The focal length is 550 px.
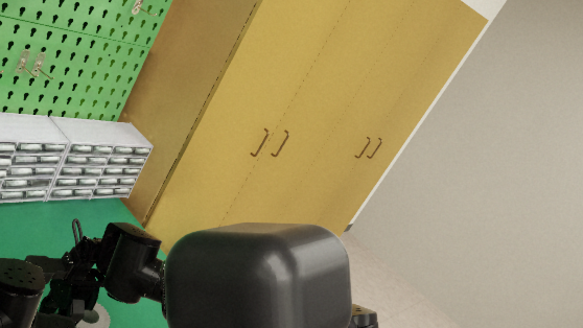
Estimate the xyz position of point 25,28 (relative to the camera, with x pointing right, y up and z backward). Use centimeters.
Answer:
(-71.0, 36.3, -139.2)

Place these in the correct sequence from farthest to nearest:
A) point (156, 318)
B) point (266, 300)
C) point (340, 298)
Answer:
point (156, 318) → point (340, 298) → point (266, 300)

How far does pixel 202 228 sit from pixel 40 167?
0.953 m

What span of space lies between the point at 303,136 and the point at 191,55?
2.548 ft

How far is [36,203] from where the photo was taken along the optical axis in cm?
158.3

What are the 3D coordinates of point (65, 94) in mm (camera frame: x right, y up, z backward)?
(-695, 214, -1621)

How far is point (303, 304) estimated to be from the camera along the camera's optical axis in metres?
0.472

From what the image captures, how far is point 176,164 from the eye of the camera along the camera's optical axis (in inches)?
77.45

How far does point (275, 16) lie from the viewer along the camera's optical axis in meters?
1.857

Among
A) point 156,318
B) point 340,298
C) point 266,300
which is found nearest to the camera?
point 266,300

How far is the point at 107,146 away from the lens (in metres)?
1.664

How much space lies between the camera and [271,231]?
508 mm

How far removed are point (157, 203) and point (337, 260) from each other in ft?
5.209

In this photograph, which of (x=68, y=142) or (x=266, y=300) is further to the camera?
(x=68, y=142)

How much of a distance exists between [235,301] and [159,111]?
1.615 metres

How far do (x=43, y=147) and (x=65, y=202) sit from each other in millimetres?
249

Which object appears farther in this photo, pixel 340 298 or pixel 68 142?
pixel 68 142

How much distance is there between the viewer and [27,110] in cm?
155.3

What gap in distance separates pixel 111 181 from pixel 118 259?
0.857 m

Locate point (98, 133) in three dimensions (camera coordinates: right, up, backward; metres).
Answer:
(-0.610, 0.097, -1.688)

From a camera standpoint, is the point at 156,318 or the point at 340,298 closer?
the point at 340,298

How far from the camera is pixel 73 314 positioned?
103.6cm

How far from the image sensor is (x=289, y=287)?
464 mm
